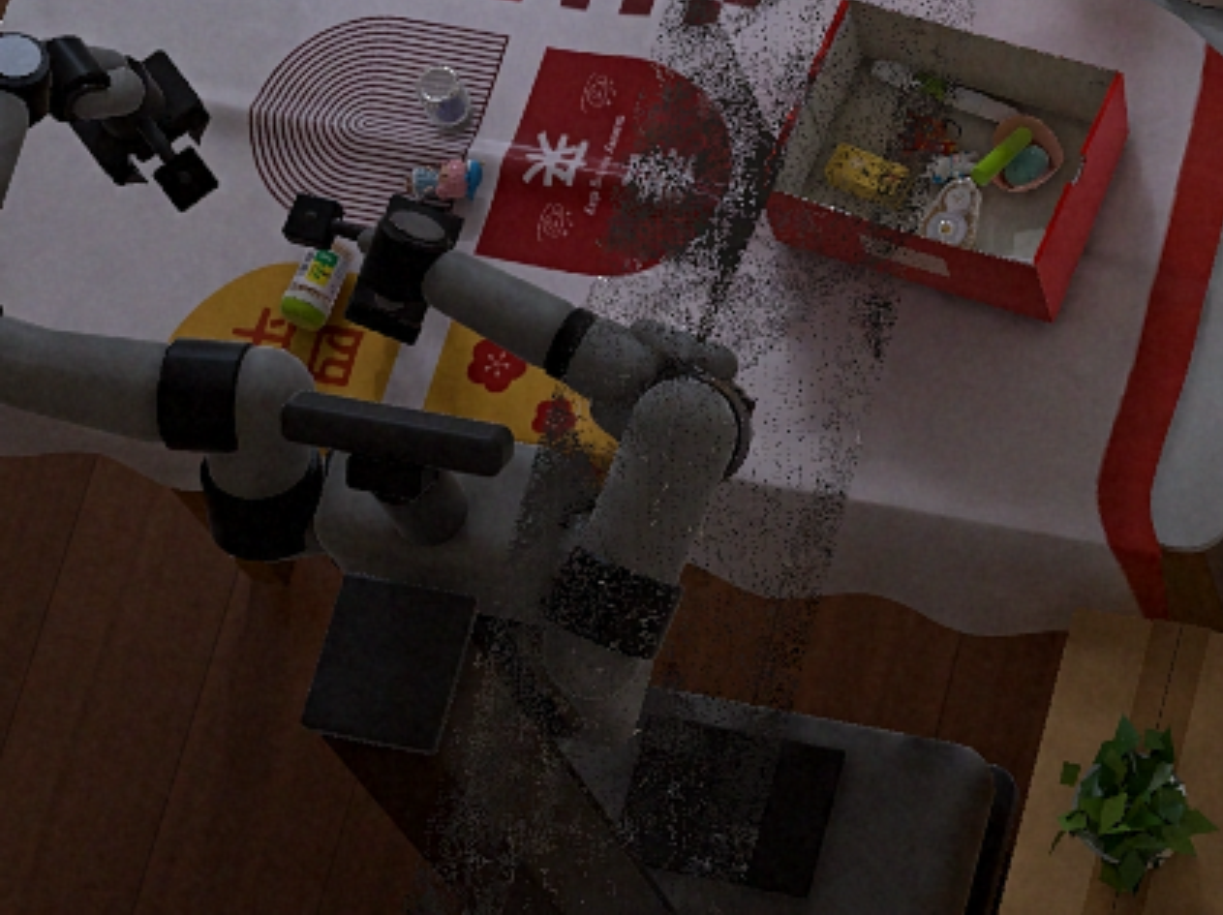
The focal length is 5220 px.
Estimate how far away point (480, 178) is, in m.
4.635
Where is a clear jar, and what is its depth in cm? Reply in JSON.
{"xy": [440, 97], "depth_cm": 462.7}
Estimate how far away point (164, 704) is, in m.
5.350
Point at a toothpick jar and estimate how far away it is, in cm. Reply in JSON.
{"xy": [315, 271], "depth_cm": 460.6}
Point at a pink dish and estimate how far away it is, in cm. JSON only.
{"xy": [1038, 126], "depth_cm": 454.2}
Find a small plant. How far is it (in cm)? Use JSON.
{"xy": [1119, 806], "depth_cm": 426.6}
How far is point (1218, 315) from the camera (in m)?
4.467
